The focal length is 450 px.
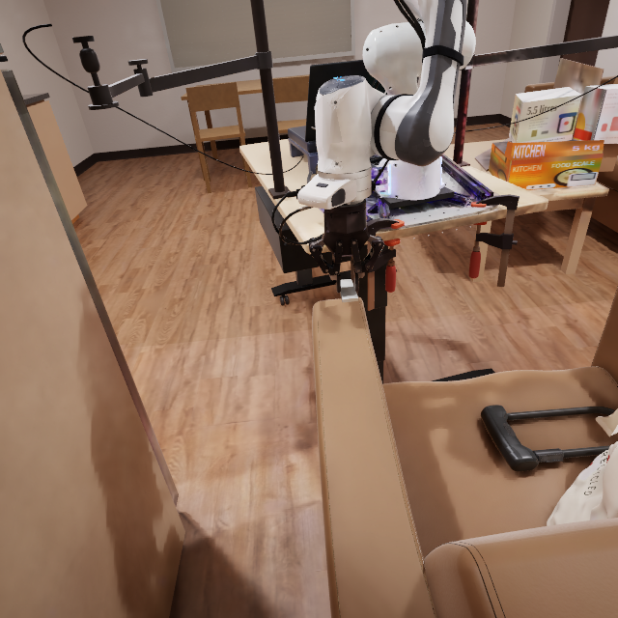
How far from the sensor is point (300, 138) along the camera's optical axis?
1.580 meters

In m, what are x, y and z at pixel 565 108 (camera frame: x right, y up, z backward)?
(1.217, 0.951, -2.115)

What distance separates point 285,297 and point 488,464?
1504mm

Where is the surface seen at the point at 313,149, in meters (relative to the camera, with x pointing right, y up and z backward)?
(0.015, 0.544, -1.515)

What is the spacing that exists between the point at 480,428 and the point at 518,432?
0.070 metres

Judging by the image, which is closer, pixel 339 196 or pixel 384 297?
pixel 339 196

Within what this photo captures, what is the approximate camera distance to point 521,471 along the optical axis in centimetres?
79.8

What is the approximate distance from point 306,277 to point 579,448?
1.532 metres

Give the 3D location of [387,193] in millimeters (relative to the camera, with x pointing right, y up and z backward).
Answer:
(208, 305, -1176)

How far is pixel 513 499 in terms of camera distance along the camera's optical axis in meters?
0.760

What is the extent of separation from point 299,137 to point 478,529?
1.337 metres

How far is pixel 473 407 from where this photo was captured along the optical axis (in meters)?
0.931

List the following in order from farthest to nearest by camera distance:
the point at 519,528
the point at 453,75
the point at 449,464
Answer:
the point at 449,464 → the point at 519,528 → the point at 453,75

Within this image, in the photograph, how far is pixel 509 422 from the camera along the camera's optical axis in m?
0.893

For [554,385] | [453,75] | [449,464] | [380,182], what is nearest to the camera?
[453,75]

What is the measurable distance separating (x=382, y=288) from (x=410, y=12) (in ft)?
2.283

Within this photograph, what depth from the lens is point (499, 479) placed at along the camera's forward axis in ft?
2.603

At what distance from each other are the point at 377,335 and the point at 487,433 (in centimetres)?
49.1

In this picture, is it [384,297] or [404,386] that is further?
[384,297]

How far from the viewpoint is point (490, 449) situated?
848mm

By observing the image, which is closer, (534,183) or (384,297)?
(384,297)

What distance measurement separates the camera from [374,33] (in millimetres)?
981

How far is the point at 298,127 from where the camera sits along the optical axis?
172.6 cm
